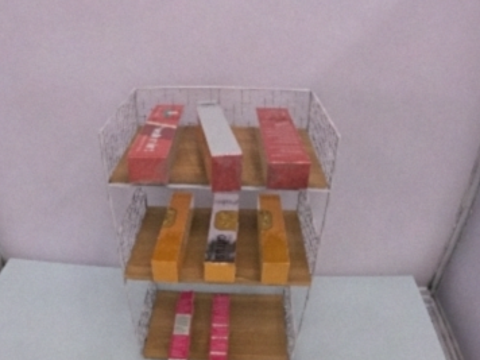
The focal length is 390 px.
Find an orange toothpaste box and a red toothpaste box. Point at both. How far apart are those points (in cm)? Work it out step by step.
Orange toothpaste box: pixel (169, 244), depth ≈ 58.3 cm
Red toothpaste box: pixel (277, 142), depth ≈ 50.1 cm
Difference across the image ≈ 20.8 cm
Depth difference = 58.3 - 50.1 = 8.2 cm
Straight-line distance = √(difference across the image² + depth difference²) = √(20.8² + 8.2²) = 22.4 cm
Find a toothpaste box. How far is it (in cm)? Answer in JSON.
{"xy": [212, 143], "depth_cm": 46.9}
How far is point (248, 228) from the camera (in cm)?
68.4
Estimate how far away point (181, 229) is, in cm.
61.3
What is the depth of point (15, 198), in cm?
88.0
